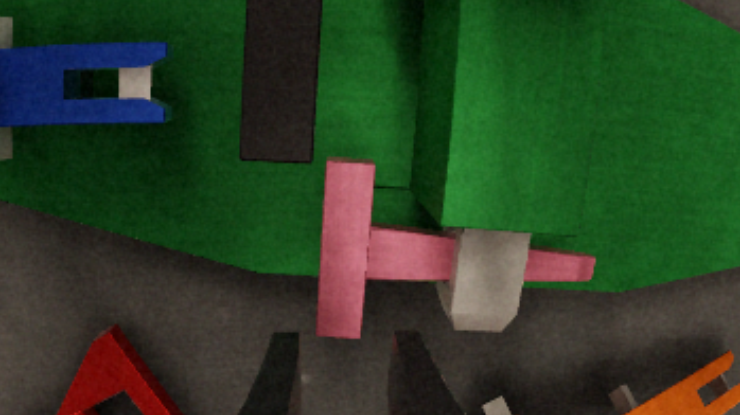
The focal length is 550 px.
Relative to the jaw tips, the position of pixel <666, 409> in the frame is lower.
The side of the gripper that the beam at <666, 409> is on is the right.
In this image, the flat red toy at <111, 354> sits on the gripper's left.
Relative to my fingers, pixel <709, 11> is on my right.
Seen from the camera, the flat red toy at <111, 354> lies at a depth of 7.0 in.
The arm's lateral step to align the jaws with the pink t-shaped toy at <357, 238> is 0.1 in right.
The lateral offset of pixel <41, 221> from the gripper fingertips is 4.1 in left.
